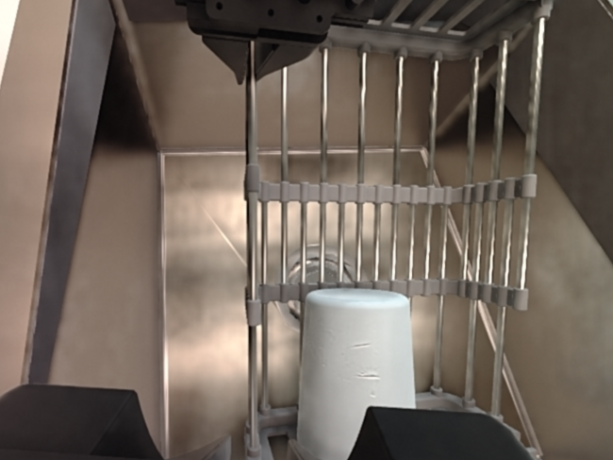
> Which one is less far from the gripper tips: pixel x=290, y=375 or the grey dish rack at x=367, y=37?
pixel x=290, y=375
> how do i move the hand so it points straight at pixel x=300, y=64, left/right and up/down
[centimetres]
right by 2.6, then up by 20.4
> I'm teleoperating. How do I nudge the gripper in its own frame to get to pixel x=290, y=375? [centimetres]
right by 2.1, then down by 7.7, then forward by 13.9
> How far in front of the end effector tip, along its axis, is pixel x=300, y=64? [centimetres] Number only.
23.3
